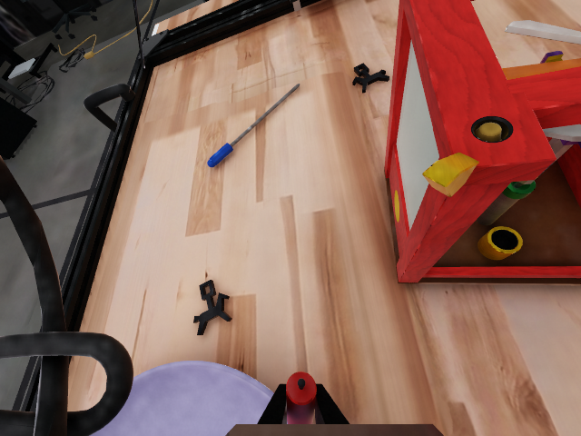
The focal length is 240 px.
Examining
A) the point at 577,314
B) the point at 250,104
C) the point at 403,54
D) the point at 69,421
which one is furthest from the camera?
the point at 250,104

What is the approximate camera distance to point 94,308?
0.918 feet

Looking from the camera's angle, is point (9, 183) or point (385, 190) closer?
point (9, 183)

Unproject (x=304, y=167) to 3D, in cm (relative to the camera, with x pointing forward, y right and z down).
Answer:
(27.8, 1.6, -5.8)

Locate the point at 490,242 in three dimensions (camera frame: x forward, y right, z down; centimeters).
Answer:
(17.1, 14.1, 1.8)

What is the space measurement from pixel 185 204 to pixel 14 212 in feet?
0.81

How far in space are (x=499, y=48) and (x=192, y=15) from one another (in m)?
0.60

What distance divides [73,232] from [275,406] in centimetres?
196.7

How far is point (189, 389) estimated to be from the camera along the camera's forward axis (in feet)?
0.65

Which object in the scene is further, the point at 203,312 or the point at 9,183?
the point at 203,312

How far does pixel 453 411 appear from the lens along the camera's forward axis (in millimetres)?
160

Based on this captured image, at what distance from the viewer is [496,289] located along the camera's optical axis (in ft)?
0.59

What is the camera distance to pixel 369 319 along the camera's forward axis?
0.20m

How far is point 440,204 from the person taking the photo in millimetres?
79

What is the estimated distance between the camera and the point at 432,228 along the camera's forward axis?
0.09 meters

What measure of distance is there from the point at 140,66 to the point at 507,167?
61.1cm

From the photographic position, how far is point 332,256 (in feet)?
0.74
